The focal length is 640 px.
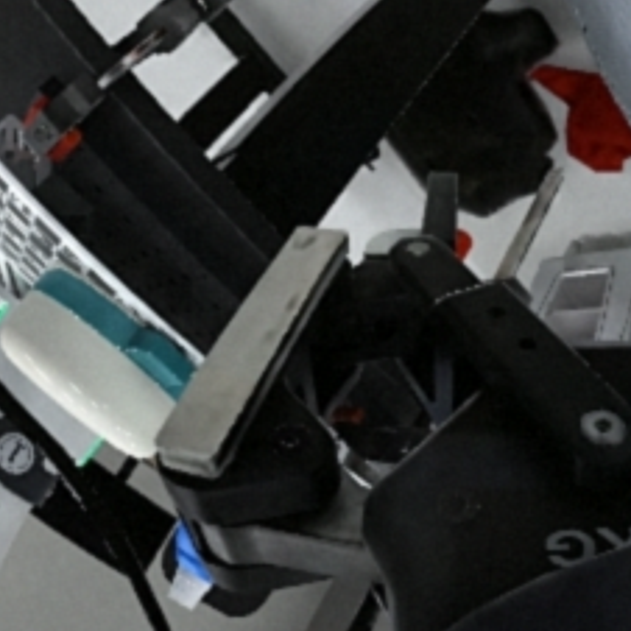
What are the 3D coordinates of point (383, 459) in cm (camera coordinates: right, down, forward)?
(3.8, 8.5, 37.2)

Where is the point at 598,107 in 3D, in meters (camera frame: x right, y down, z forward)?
(0.473, -0.349, 0.964)

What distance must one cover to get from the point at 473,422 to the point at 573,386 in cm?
1.5

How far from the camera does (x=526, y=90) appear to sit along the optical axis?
1.01 meters

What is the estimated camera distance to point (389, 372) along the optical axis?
1.247 ft

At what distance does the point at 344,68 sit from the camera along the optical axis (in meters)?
0.47

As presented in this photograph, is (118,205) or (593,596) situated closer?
(593,596)

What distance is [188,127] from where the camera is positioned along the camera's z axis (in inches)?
46.11

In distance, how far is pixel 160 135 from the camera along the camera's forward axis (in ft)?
1.01

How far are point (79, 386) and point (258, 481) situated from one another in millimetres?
278

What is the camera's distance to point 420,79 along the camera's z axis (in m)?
0.52

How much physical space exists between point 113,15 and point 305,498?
5.911 ft

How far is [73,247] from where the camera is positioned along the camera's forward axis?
0.32 m

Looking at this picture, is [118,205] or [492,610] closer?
[492,610]

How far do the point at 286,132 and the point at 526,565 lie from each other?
1.345 ft

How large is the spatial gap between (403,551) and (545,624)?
2.9 cm

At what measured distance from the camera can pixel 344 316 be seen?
0.392ft

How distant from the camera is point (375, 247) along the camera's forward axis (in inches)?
5.26

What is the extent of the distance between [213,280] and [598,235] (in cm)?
112.3

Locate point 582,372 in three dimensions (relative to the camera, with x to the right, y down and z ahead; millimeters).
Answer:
(35, 8, 80)
